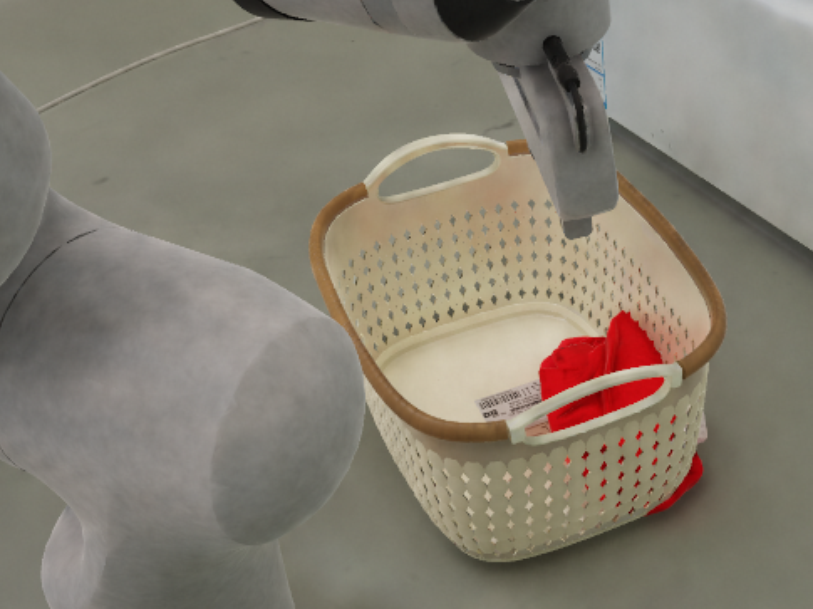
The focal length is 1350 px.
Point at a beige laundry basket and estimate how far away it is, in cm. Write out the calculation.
Pixel: (441, 408)
Endpoints: (453, 134), (619, 526)
Apparent size = sqrt((619 - 453)**2 + (526 - 134)**2) = 426 px
Physical size ~ 31.7 cm
Depth = focal length * physical size / apparent size = 1350 * 31.7 / 426 = 100.5 cm
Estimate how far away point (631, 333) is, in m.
0.988
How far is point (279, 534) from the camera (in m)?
0.523
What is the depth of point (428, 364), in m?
1.049
